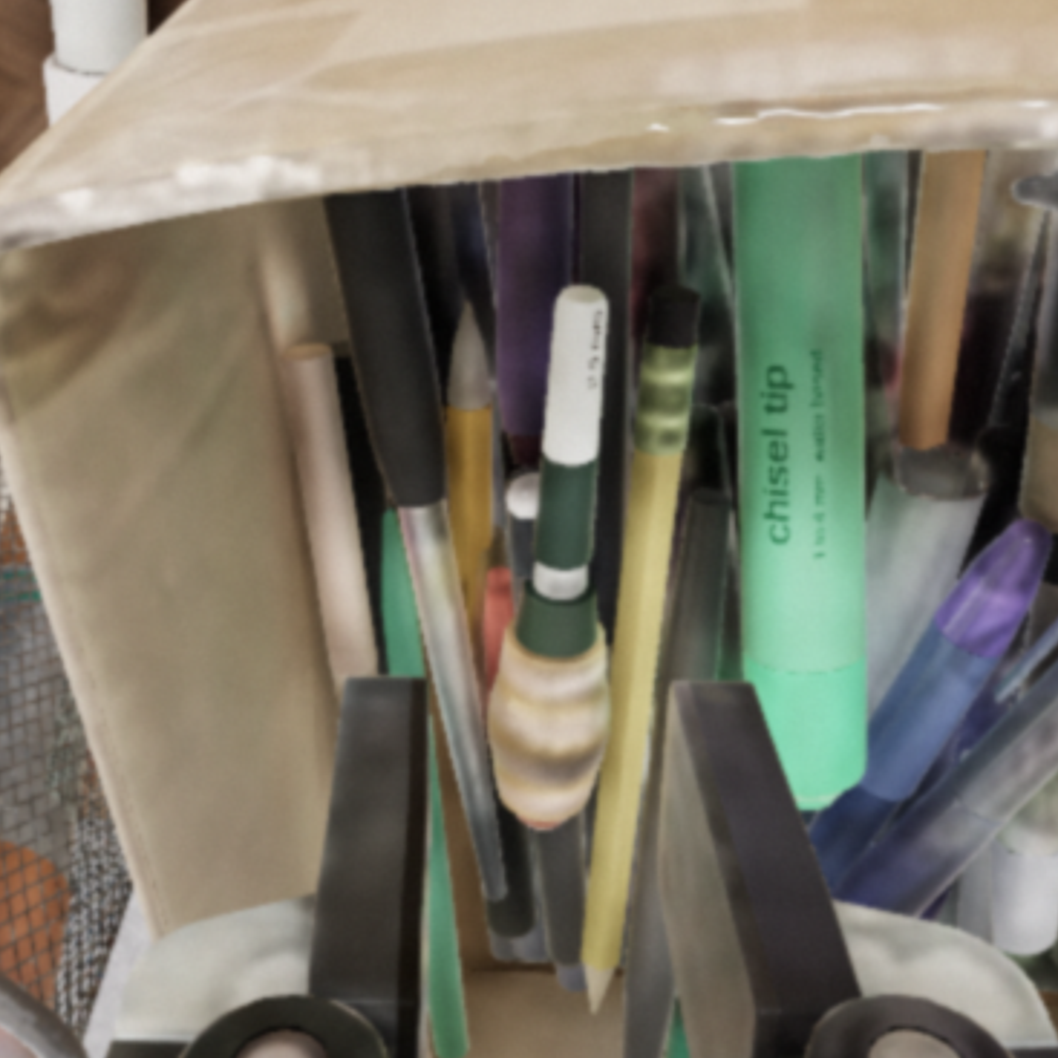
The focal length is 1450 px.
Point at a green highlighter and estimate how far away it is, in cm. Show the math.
Location: (776, 298)
Endpoints: (738, 414), (864, 413)
Span in pixels = sqrt((864 - 738)**2 + (414 - 413)**2) = 126 px
Actual span ~ 1.7 cm
Distance = focal length * actual span / span in pixels = 1450 * 1.7 / 126 = 19.6 cm
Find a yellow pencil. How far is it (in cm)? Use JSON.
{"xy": [652, 430], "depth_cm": 19.7}
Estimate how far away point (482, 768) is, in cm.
23.0
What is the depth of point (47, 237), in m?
0.127
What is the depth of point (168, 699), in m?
0.178
